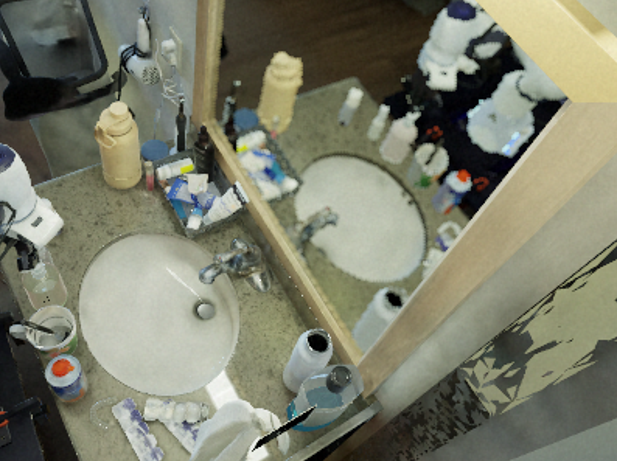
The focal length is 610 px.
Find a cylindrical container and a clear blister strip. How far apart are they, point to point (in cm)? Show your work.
Cylindrical container: at (297, 368), depth: about 124.3 cm
Clear blister strip: at (173, 409), depth: about 129.2 cm
Offset in the image plane: about 28.4 cm
Depth offset = 129.2 - 124.3 = 4.9 cm
Straight-line distance = sqrt(offset in the image plane^2 + depth offset^2) = sqrt(28.4^2 + 4.9^2) = 28.8 cm
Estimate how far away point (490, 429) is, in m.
0.980
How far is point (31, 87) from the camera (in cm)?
193.8
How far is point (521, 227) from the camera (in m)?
0.713
